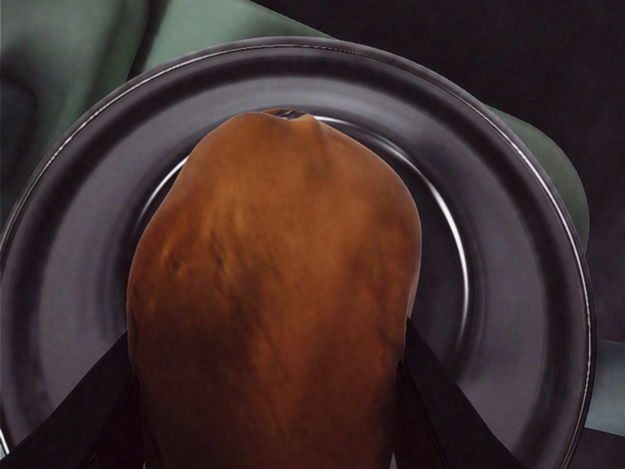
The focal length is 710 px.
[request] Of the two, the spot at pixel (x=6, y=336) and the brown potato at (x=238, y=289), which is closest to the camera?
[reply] the brown potato at (x=238, y=289)
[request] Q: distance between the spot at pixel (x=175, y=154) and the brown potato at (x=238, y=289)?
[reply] Looks like 5.9 inches.
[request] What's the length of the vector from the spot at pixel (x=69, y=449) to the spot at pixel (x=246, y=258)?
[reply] Around 1.6 inches.
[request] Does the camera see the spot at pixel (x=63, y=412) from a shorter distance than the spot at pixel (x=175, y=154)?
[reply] yes
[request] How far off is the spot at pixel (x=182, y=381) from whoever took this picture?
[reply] The spot at pixel (x=182, y=381) sits about 4.9 inches away.
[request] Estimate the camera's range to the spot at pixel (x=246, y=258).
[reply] I'd estimate 4.7 inches.
